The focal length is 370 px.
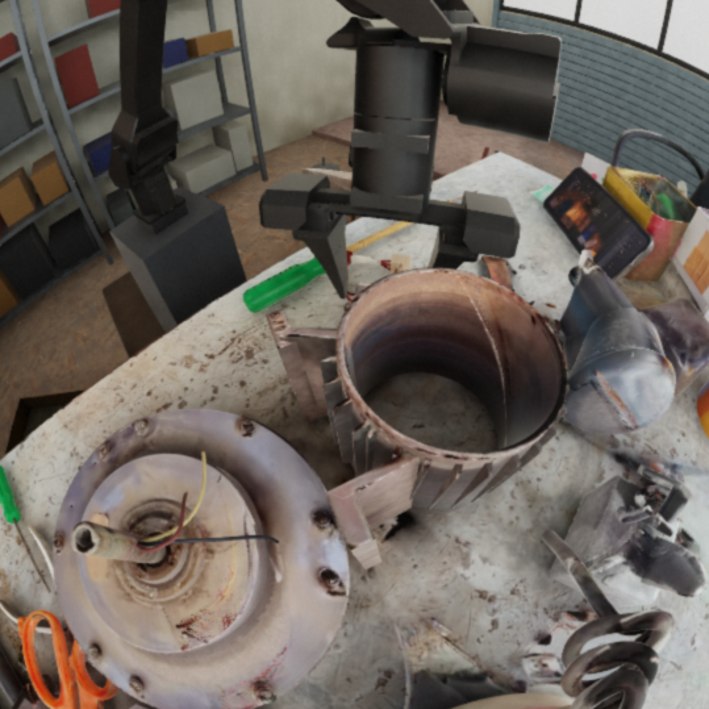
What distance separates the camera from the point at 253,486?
0.196m

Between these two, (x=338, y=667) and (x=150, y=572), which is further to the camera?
(x=338, y=667)

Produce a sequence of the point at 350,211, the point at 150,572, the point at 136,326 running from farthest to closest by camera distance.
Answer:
the point at 136,326
the point at 350,211
the point at 150,572

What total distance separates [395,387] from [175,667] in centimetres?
25.0

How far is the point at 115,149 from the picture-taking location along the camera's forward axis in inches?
13.13

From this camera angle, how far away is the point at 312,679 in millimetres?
170

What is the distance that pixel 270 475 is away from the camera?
201 mm

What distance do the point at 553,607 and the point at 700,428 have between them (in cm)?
22.8

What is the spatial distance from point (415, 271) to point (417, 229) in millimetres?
227

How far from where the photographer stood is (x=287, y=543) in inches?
6.96

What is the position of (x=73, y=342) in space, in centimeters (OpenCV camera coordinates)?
(-136.0, -3.3, 144.5)

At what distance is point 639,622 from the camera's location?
0.095m

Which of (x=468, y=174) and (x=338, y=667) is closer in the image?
(x=338, y=667)

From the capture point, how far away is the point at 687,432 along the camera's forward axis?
0.797 ft

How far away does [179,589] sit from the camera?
5.60 inches

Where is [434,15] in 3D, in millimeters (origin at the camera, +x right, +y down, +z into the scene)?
(38, -165, 125)

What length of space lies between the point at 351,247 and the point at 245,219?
5.823ft

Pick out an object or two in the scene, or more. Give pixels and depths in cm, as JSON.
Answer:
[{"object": "green handled screwdriver", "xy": [284, 287], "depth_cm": 34.1}, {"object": "blue grey cylinder", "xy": [618, 349], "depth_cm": 21.1}, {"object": "finned motor housing", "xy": [512, 345], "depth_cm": 22.3}, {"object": "stepped metal motor disc", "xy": [216, 543], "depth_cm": 15.9}]
